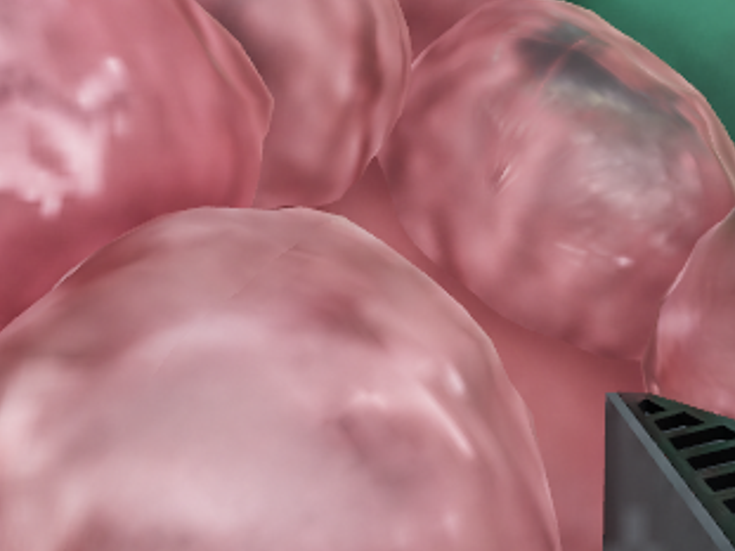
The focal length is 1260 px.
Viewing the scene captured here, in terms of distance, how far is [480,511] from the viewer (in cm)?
11.0

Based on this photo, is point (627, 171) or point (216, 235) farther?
point (627, 171)

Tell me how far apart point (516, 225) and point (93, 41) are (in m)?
0.072

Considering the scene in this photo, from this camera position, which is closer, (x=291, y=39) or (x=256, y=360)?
(x=256, y=360)

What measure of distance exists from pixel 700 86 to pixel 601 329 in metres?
0.065

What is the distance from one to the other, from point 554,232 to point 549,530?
6.7 cm

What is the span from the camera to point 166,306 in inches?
4.38

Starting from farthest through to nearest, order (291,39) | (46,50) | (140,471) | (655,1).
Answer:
1. (655,1)
2. (291,39)
3. (46,50)
4. (140,471)

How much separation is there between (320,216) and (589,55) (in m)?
0.074

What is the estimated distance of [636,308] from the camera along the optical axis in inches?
7.26

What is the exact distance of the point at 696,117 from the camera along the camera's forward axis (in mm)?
188

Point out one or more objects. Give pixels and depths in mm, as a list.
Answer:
- meatball (369, 493): 105 mm

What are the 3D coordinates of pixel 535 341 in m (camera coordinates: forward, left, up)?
(0.187, -0.025, -0.010)

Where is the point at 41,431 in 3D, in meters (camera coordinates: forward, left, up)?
(0.105, 0.027, -0.013)

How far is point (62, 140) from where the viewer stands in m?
0.127

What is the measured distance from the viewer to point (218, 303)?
4.42 inches

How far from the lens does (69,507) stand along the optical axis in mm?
102

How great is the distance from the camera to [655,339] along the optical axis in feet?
0.581
